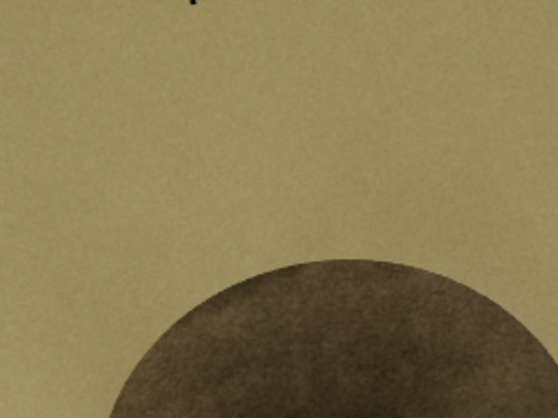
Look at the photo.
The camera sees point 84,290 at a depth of 0.24 m.
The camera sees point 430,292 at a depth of 0.44 m.
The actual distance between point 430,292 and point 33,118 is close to 0.34 m.
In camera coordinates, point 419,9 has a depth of 0.21 m.
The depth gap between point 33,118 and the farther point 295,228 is 0.12 m.
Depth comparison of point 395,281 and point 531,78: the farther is point 395,281.
